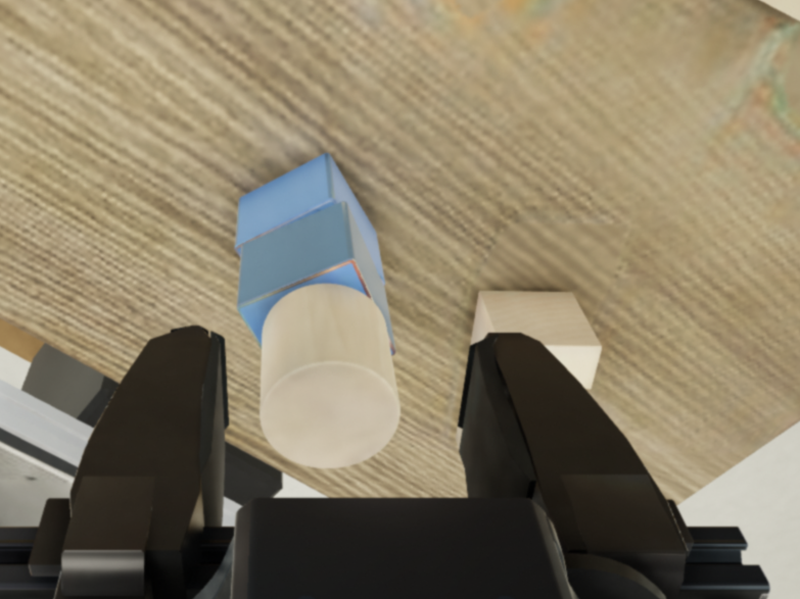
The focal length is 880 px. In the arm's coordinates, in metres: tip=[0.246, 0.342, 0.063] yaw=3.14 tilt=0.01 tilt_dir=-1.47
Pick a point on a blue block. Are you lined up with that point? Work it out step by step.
Blue block: pixel (264, 258)
Spot straight below the gripper: (320, 131)
Error right in the picture ≈ -0.015 m
Error up in the picture ≈ -0.015 m
Picture right, in the arm's axes = (cos(yaw), sin(yaw)) = (cos(3.14), sin(3.14)) = (-1.000, 0.002)
Picture up, in the arm's axes = (-sin(yaw), cos(yaw)) = (-0.002, -1.000)
Move = error right × picture right + error up × picture up = -0.015 × (-1.000, 0.002) + (-0.015) × (-0.002, -1.000) = (0.015, 0.015) m
Goal = tip + move = (0.246, 0.342) + (0.015, 0.015) = (0.261, 0.357) m
Length of the move = √(0.015² + 0.015²) = 0.021 m
Lined up (within 0.02 m)? 0.021 ≥ 0.02, so no
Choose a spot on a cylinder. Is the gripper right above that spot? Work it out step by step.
Cylinder: pixel (335, 368)
Spot straight below the gripper: (320, 131)
Error right in the picture ≈ 0.000 m
Error up in the picture ≈ -0.013 m
Picture right, in the arm's axes = (cos(yaw), sin(yaw)) = (cos(3.14), sin(3.14)) = (-1.000, 0.002)
Picture up, in the arm's axes = (-sin(yaw), cos(yaw)) = (-0.002, -1.000)
Move = error right × picture right + error up × picture up = 0.000 × (-1.000, 0.002) + (-0.013) × (-0.002, -1.000) = (0.000, 0.013) m
Goal = tip + move = (0.246, 0.342) + (0.000, 0.013) = (0.246, 0.355) m
Length of the move = √(0.000² + 0.013²) = 0.013 m
Lined up (within 0.02 m)? 0.013 < 0.02, so yes
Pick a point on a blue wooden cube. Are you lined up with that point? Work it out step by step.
Blue wooden cube: pixel (276, 201)
Spot straight below the gripper: (320, 131)
Error right in the picture ≈ -0.012 m
Error up in the picture ≈ -0.013 m
Picture right, in the arm's axes = (cos(yaw), sin(yaw)) = (cos(3.14), sin(3.14)) = (-1.000, 0.002)
Picture up, in the arm's axes = (-sin(yaw), cos(yaw)) = (-0.002, -1.000)
Move = error right × picture right + error up × picture up = -0.012 × (-1.000, 0.002) + (-0.013) × (-0.002, -1.000) = (0.012, 0.013) m
Goal = tip + move = (0.246, 0.342) + (0.012, 0.013) = (0.258, 0.355) m
Length of the move = √(0.012² + 0.013²) = 0.018 m
Lined up (within 0.02 m)? 0.018 < 0.02, so yes
